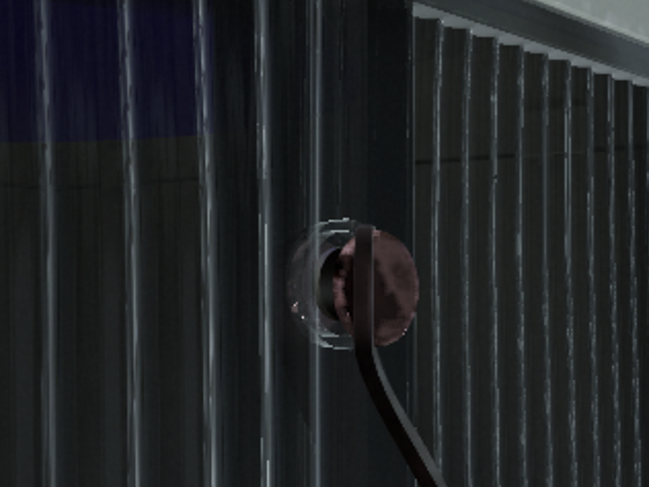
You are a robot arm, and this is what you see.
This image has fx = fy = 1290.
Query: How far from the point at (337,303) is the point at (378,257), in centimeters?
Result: Approx. 0.9 cm
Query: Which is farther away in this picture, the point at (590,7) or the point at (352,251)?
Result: The point at (590,7)
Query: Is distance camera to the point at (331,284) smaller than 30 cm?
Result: Yes
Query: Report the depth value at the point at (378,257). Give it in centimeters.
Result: Approx. 16.9 cm
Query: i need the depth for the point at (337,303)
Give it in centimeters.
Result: Approx. 16.5 cm
